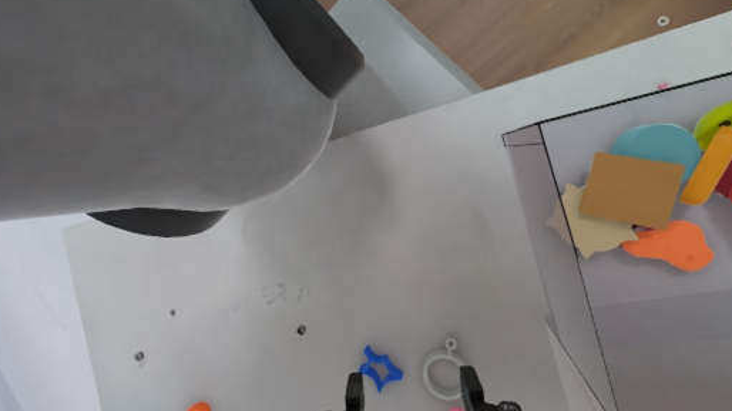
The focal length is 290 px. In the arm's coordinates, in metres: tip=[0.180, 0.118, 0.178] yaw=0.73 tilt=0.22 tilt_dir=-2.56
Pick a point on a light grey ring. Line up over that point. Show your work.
Light grey ring: pixel (453, 396)
Spot straight below the gripper: (429, 281)
Gap right in the image ≈ 0.017 m
Gap up in the image ≈ -0.114 m
Image right, in the arm's axes = (cos(yaw), sin(yaw)) = (cos(0.73), sin(0.73)) = (0.745, 0.667)
Image up, in the arm's axes = (-sin(yaw), cos(yaw)) = (-0.667, 0.745)
Move = gap right * image right + gap up * image up = 0.017 * (0.745, 0.667) + (-0.114) * (-0.667, 0.745) = (0.089, -0.074) m
New position = tip + move = (0.180, 0.118) + (0.089, -0.074) = (0.269, 0.044) m
Length of the move = sqrt(0.089^2 + (-0.074)^2) = 0.116 m
Already lined up (within 0.02 m)? 0.116 >= 0.02, so no
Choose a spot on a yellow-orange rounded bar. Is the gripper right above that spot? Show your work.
Yellow-orange rounded bar: pixel (702, 177)
Spot straight below the gripper: (429, 281)
Gap right in the image ≈ 0.217 m
Gap up in the image ≈ 0.100 m
Image right, in the arm's axes = (cos(yaw), sin(yaw)) = (cos(0.73), sin(0.73)) = (0.745, 0.667)
Image up, in the arm's axes = (-sin(yaw), cos(yaw)) = (-0.667, 0.745)
Move = gap right * image right + gap up * image up = 0.217 * (0.745, 0.667) + 0.100 * (-0.667, 0.745) = (0.095, 0.219) m
New position = tip + move = (0.180, 0.118) + (0.095, 0.219) = (0.275, 0.337) m
Length of the move = sqrt(0.095^2 + 0.219^2) = 0.239 m
Lined up (within 0.02 m)? 0.239 >= 0.02, so no
